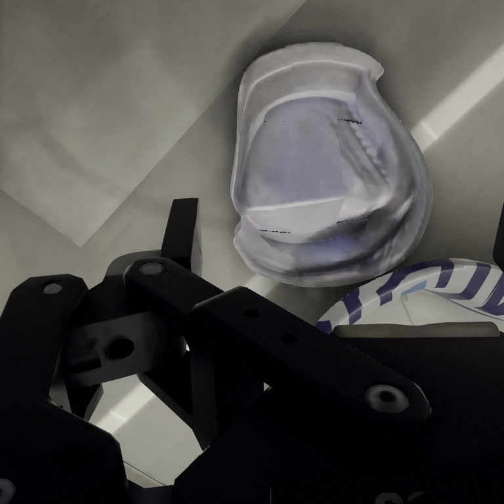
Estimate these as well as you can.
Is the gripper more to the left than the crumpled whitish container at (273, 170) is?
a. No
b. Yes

a

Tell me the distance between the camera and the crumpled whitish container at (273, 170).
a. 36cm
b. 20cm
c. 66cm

b

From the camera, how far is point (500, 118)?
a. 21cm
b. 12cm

a

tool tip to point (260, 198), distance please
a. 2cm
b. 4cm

b

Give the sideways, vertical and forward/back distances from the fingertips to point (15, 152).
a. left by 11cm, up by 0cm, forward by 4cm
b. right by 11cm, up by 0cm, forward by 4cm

a

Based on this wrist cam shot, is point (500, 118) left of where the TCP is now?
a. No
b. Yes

a

